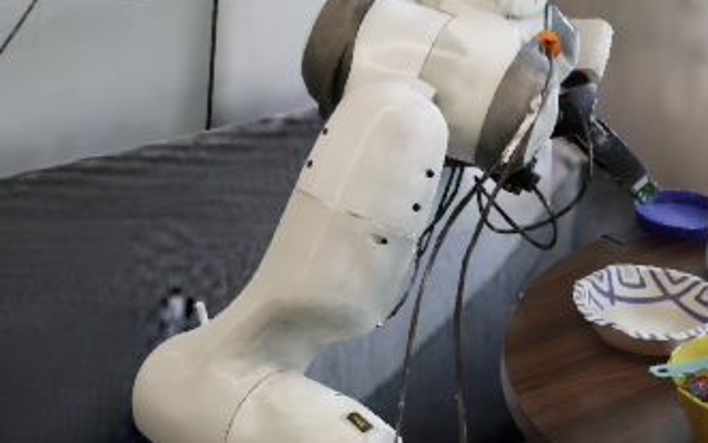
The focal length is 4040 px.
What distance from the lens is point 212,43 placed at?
506.9 centimetres

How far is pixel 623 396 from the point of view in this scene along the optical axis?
12.111 ft

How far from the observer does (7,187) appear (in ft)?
15.40

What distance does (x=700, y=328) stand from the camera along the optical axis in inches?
147.45

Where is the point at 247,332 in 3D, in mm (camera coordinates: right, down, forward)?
(-86, 90, 3258)

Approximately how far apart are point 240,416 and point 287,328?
3.19 inches

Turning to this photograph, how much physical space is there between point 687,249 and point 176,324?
0.90 metres

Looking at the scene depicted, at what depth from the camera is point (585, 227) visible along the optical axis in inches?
195.23

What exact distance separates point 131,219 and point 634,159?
988mm

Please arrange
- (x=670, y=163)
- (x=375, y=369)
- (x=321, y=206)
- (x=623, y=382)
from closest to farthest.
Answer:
(x=321, y=206), (x=623, y=382), (x=375, y=369), (x=670, y=163)

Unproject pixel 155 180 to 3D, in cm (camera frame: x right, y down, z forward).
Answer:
(-23.5, -4.8, 476.1)

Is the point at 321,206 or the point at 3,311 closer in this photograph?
the point at 321,206

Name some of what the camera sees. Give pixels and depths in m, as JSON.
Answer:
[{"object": "white patterned dish", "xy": [676, 300], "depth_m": 3.846}]

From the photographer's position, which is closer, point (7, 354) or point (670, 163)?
point (7, 354)

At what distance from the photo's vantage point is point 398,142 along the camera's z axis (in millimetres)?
3233

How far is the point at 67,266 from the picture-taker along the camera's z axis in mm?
4623

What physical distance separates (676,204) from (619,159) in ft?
0.74

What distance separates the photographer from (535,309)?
3.84 m
